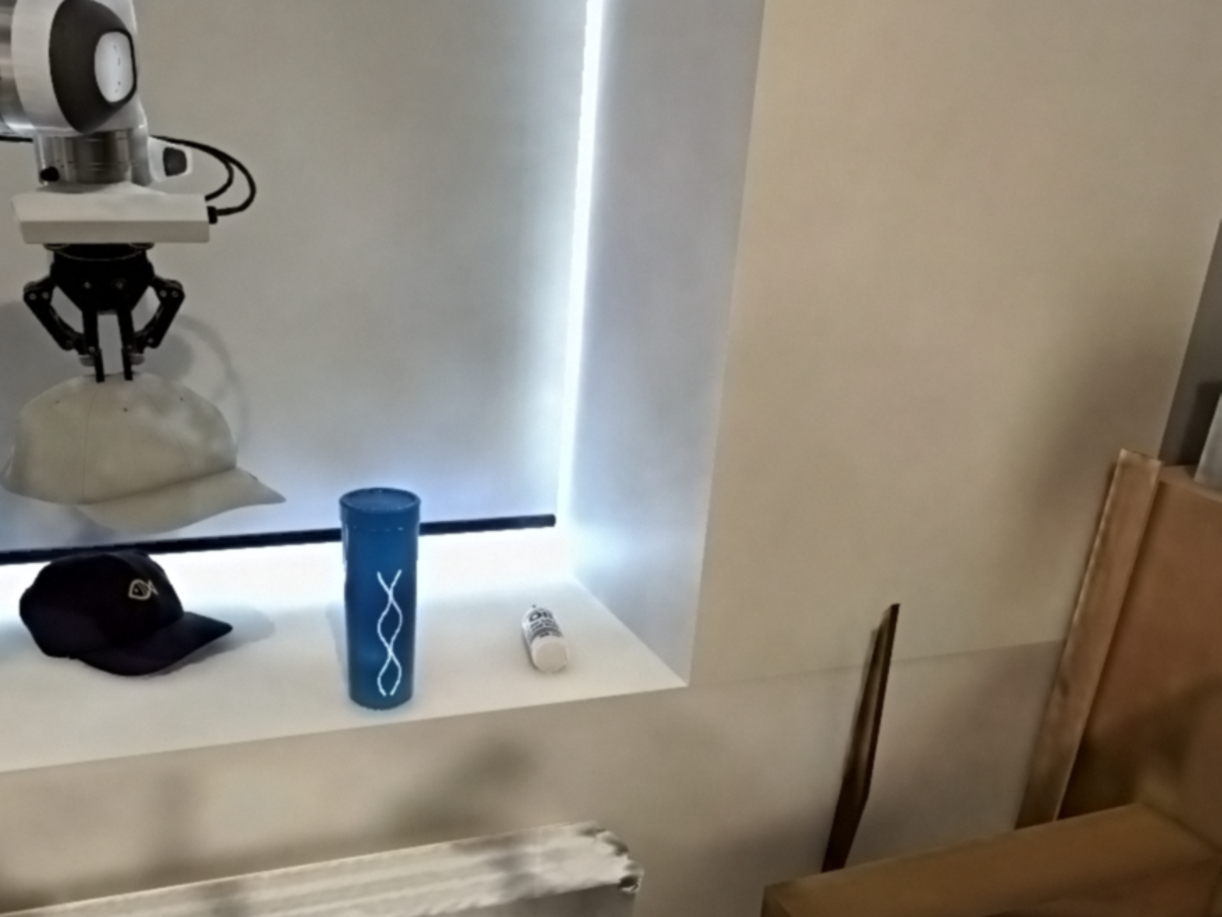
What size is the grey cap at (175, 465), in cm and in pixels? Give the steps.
Physical span ≈ 24.1 cm
Opposite edges: (19, 413), (282, 501)
Span in the image = √((282 − 19)² + (501 − 413)²) = 277 px
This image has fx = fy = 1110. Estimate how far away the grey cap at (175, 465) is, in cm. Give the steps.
Distance from the camera = focal length × physical span / span in the image = 1110 × 24.1 / 277 = 96.6 cm
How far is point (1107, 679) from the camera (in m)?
1.339
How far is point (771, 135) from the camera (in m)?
1.019
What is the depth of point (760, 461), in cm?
114.5
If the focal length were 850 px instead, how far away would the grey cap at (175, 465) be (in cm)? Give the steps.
Distance from the camera = focal length × physical span / span in the image = 850 × 24.1 / 277 = 74.0 cm
